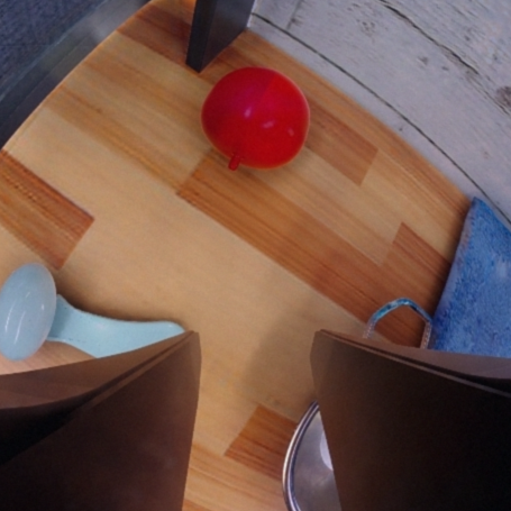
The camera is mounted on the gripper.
Distance from the fingertips to the red sphere: eight centimetres.
Aligning the TCP with the brush requires a shift to the left.
With respect to the fingers, point (120, 44) is located on the left.
